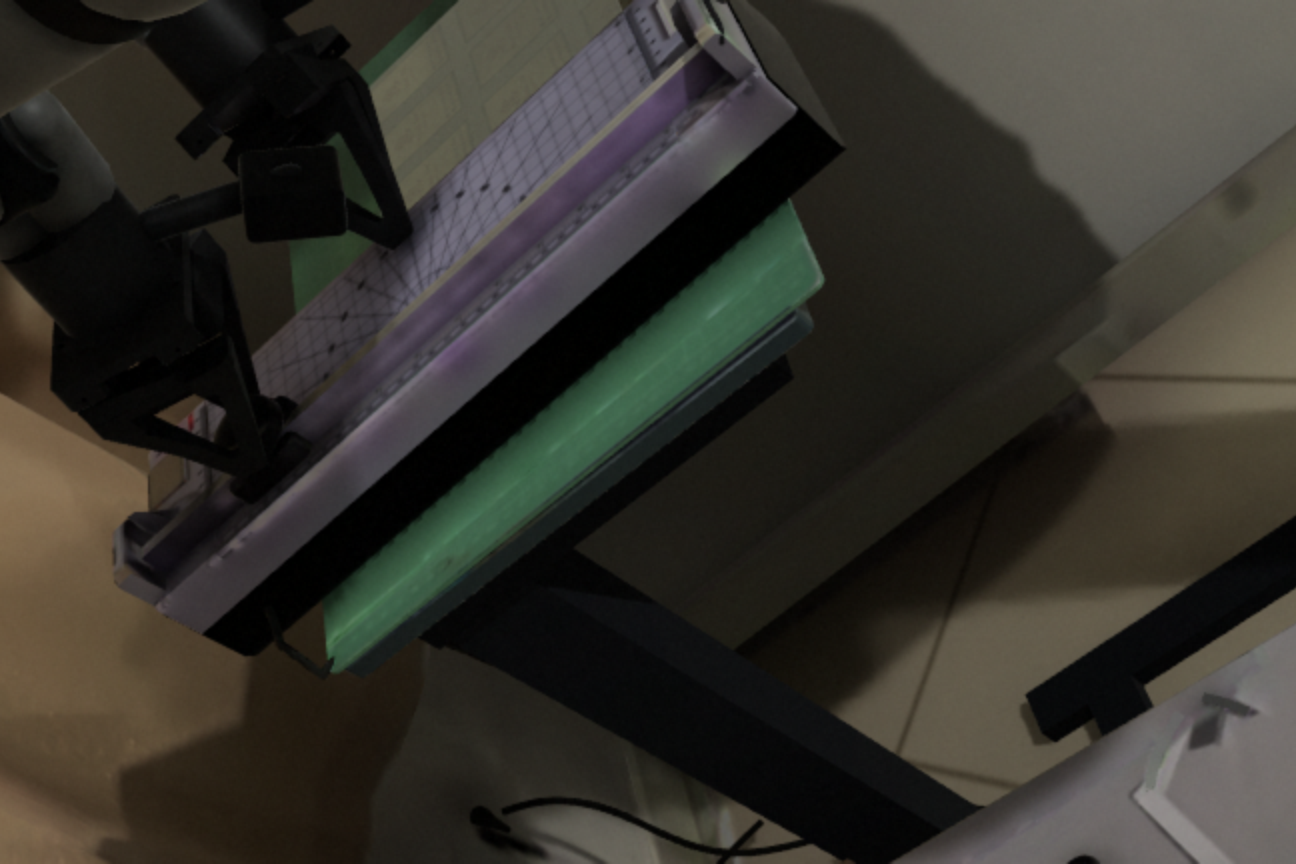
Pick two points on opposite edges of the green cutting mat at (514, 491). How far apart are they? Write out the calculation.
Actual size ≈ 30.4 cm
Edge pixels: (328, 652), (807, 240)
Apparent size = √((807 - 328)² + (652 - 240)²) = 632 px
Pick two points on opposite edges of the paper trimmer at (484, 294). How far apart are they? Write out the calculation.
Actual size ≈ 39.9 cm
Edge pixels: (135, 595), (782, 38)
Apparent size = √((782 - 135)² + (595 - 38)²) = 854 px
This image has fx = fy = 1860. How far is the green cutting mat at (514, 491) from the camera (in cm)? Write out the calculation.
Depth = focal length · actual size / apparent size = 1860 · 30.4 / 632 = 89.5 cm
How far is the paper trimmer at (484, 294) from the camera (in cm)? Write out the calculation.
Depth = focal length · actual size / apparent size = 1860 · 39.9 / 854 = 86.9 cm
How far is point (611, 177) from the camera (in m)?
0.80
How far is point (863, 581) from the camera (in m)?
2.03
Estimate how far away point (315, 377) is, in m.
0.89
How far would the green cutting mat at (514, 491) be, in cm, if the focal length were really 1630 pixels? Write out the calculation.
Depth = focal length · actual size / apparent size = 1630 · 30.4 / 632 = 78.4 cm
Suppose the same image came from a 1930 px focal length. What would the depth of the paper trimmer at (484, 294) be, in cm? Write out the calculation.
Depth = focal length · actual size / apparent size = 1930 · 39.9 / 854 = 90.2 cm
